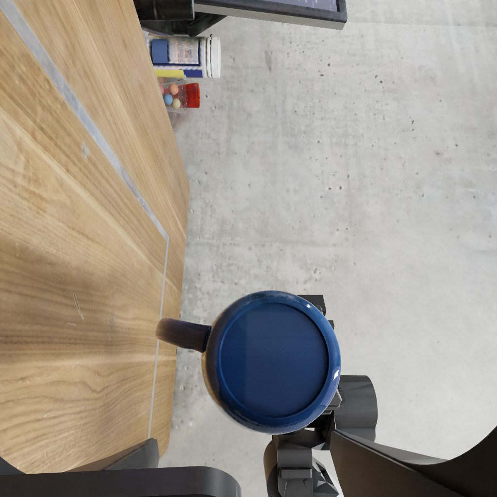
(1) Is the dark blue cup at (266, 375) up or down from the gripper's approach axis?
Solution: up
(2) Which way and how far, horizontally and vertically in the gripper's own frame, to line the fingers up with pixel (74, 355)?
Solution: left 17.7 cm / down 10.6 cm
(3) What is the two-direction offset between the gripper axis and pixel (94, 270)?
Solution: left 17.2 cm / down 4.1 cm
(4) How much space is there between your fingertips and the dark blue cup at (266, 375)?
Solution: 3.1 cm
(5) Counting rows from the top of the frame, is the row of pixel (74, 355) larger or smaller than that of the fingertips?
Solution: smaller
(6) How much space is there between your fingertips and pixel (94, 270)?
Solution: 32.5 cm
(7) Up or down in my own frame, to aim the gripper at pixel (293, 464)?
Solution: down
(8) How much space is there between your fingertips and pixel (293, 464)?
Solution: 24.4 cm
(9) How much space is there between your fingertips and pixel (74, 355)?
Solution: 28.7 cm
